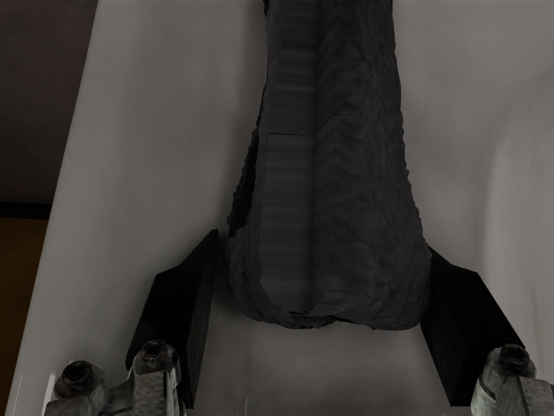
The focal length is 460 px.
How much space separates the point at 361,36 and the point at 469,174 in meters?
0.079

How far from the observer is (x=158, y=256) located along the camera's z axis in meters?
0.140

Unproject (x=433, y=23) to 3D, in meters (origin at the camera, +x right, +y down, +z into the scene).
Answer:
(0.069, -0.081, 0.204)

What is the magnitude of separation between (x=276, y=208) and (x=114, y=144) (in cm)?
5.4

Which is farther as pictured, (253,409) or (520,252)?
(520,252)

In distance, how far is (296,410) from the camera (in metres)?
0.149

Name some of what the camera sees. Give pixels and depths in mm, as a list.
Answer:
- gray cloth (332,261): 107 mm

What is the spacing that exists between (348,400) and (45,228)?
95.5 cm

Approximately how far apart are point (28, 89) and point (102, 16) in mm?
442

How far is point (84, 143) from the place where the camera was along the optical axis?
137 millimetres

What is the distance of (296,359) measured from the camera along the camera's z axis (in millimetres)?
154

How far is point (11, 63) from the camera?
0.478 metres

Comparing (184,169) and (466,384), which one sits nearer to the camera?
(466,384)

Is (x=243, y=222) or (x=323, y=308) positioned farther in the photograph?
(x=243, y=222)

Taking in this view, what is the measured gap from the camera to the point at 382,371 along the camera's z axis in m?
0.153

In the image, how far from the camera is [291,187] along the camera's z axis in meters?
0.126

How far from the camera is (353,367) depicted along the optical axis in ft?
0.502

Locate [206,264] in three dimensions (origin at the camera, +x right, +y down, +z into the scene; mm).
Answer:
(-19, 15, 127)
